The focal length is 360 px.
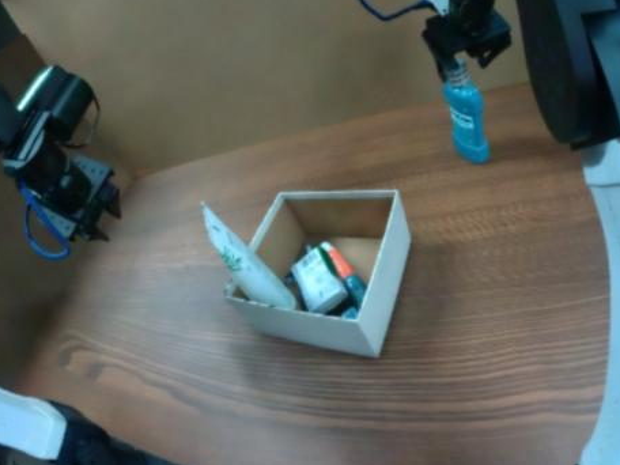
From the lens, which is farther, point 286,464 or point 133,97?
point 133,97

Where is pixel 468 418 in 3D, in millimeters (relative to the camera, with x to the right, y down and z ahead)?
(171, 202, 332)

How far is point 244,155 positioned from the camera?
880 mm

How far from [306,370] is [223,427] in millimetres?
136

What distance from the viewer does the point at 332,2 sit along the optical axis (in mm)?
587

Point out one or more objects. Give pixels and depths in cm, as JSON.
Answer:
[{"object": "white tube", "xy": [242, 259], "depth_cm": 39.0}, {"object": "blue mouthwash bottle", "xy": [468, 124], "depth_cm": 51.1}]

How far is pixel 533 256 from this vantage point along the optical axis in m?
0.416

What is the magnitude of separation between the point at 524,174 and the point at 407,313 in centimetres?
29.1

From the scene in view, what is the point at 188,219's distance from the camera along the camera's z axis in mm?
786

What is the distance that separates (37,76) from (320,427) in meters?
1.072

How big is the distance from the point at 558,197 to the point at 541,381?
27.0cm

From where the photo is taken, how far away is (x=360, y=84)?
72.1cm

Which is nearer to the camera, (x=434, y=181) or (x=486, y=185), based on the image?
(x=486, y=185)

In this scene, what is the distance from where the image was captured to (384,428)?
1.184ft

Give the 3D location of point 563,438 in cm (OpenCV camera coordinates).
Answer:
(26.1, 21.7, 26.8)

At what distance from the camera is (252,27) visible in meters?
0.651

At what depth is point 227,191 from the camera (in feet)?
2.624

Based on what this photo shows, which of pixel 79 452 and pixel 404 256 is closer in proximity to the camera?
pixel 79 452
